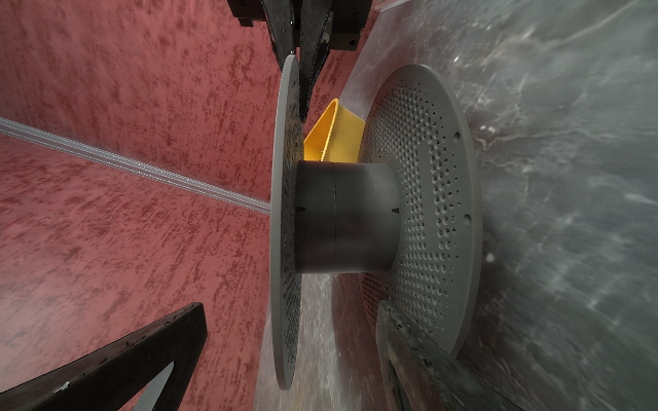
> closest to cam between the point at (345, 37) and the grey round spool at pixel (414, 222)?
The grey round spool at pixel (414, 222).
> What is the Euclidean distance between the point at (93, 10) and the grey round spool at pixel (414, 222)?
88.7cm.
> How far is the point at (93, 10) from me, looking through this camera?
53.6cm.
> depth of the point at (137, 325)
46.2cm.
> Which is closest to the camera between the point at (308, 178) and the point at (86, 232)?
The point at (308, 178).
